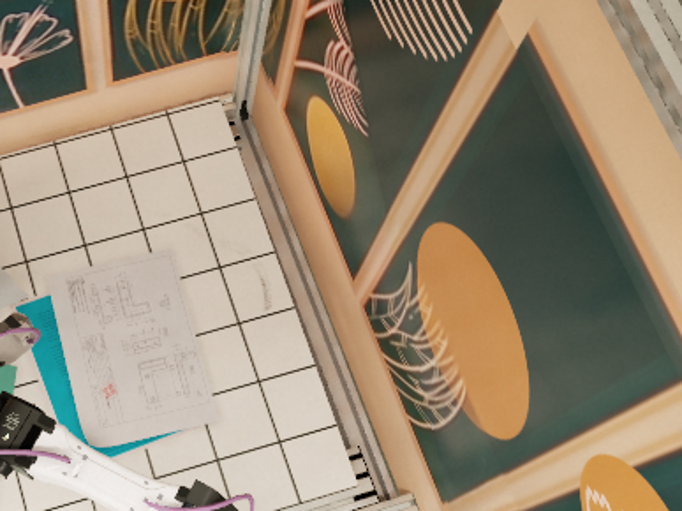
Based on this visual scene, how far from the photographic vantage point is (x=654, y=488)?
0.929 metres

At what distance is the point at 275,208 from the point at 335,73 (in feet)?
1.438

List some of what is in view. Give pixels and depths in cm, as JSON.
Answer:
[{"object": "white paper sheet", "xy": [111, 335], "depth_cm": 158.1}]

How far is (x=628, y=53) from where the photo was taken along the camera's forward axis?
0.723 meters

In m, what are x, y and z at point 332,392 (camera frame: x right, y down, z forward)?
(-0.017, 0.221, 1.667)

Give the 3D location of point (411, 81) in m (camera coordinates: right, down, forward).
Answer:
(0.071, -0.188, 1.163)

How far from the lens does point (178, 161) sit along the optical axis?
67.70 inches

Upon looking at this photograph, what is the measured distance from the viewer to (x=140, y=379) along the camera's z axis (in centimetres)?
156.2

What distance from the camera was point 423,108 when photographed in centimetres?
115.2

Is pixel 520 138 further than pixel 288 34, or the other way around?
pixel 288 34

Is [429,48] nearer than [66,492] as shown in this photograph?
Yes

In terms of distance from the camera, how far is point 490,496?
1285 millimetres

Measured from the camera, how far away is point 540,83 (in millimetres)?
920

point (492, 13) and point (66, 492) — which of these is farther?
point (66, 492)

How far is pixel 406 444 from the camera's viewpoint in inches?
60.74

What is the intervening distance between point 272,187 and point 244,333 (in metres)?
0.292

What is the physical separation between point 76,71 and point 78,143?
176mm

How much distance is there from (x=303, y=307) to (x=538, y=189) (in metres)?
0.791
